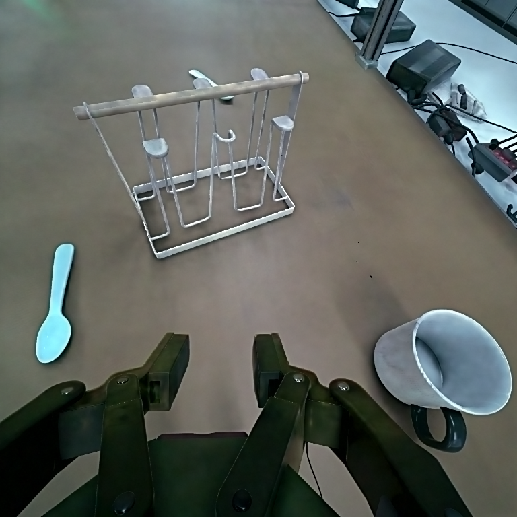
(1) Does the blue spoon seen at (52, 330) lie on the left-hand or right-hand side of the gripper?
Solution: left
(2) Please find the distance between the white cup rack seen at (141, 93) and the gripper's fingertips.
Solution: 11.0 inches
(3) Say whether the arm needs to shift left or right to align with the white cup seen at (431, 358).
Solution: right
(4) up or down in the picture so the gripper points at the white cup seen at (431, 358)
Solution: down
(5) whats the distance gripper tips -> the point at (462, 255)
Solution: 17.1 inches
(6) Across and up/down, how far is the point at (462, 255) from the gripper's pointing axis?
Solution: 14.8 inches to the right / 1.5 inches up
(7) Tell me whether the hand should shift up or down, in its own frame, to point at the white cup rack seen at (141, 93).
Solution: up
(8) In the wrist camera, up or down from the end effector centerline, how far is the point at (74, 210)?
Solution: 4.3 inches up
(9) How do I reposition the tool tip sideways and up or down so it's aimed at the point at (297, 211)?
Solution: 4.2 inches to the right / 4.4 inches up
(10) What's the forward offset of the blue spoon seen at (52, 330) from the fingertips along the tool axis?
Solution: 5.0 inches
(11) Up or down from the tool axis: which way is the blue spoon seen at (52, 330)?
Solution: down
